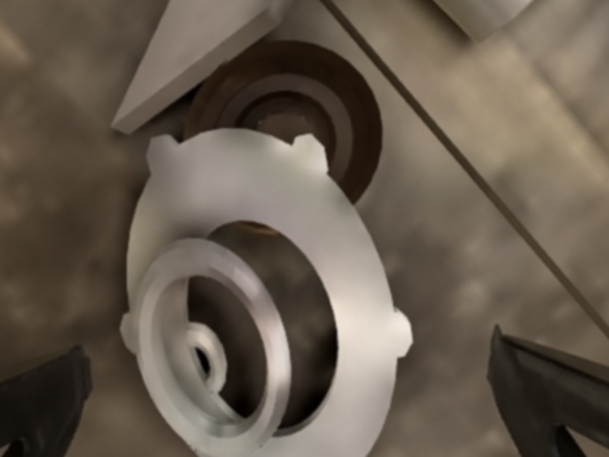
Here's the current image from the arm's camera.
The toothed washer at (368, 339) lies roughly 1 inch from the fingertips.
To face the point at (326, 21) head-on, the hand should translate 0 inches right and 3 inches up.
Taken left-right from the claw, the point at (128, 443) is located 2 inches left.
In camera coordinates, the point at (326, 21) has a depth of 4 inches.
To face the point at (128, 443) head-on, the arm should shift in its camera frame down.
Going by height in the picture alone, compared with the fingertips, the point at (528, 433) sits lower.
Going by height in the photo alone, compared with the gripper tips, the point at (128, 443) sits lower.
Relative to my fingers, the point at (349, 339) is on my right.
